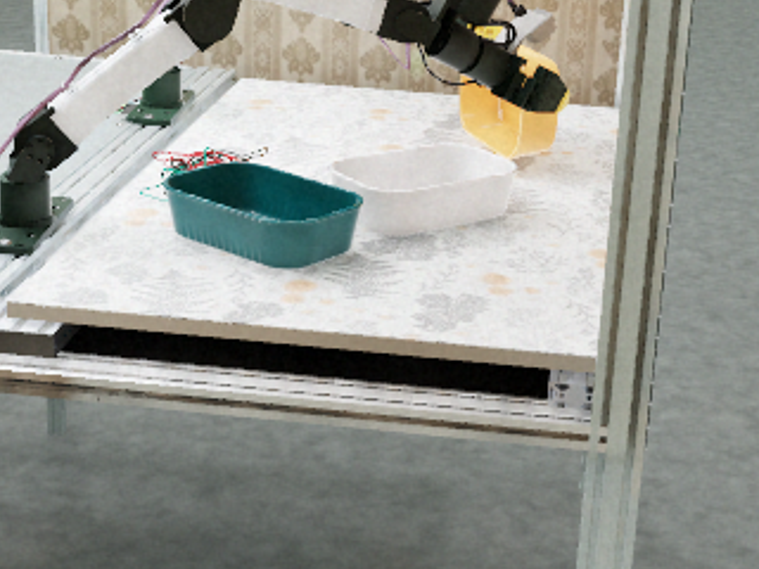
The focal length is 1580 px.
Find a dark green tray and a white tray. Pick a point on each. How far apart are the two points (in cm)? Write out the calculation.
Dark green tray: at (266, 209), depth ≈ 208.8 cm
White tray: at (473, 171), depth ≈ 223.5 cm
Difference across the image ≈ 27.6 cm
Depth difference = 223.5 - 208.8 = 14.7 cm
Straight-line distance = √(difference across the image² + depth difference²) = √(27.6² + 14.7²) = 31.3 cm
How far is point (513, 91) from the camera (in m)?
2.079
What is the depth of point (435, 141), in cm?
249.8
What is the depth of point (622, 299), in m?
1.633
